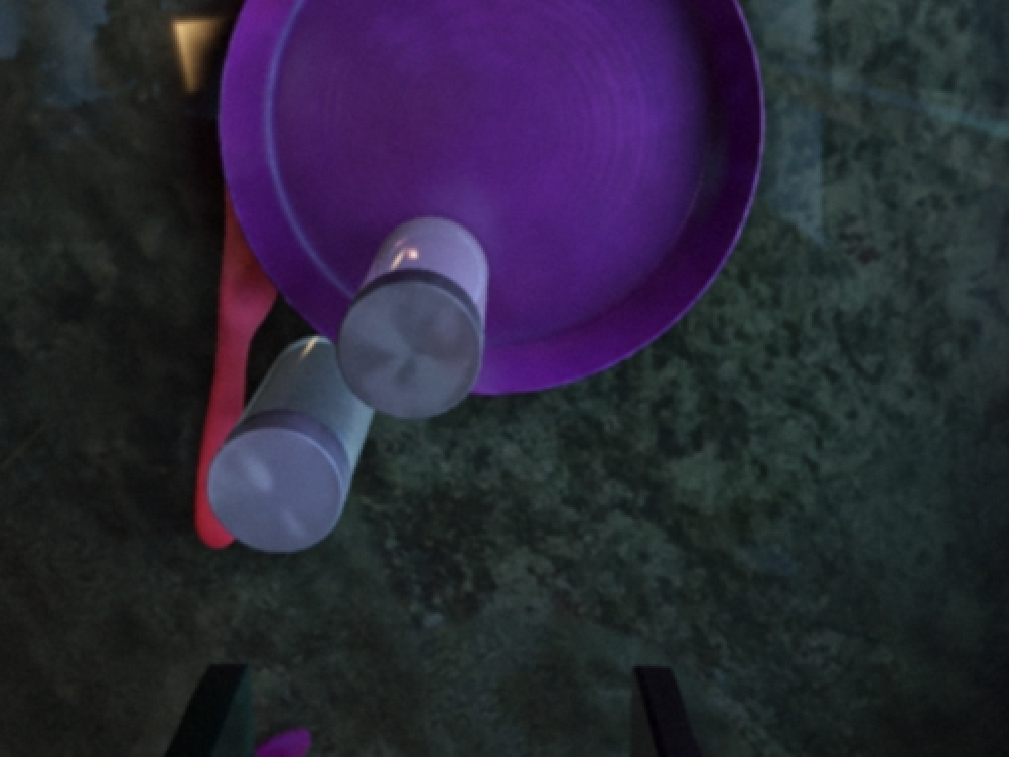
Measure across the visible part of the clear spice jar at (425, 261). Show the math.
Real span ~ 3.8 cm
Opposite edges: (378, 249), (487, 279)
Apparent span = sqrt((487 - 378)**2 + (279 - 249)**2) = 113 px
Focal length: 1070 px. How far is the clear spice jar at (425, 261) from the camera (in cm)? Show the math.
Depth = focal length * real span / apparent span = 1070 * 3.8 / 113 = 36.0 cm
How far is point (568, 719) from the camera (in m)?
0.460
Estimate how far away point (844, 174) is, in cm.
38.6
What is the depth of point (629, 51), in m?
0.373
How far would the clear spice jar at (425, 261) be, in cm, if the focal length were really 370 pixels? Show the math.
Depth = focal length * real span / apparent span = 370 * 3.8 / 113 = 12.4 cm
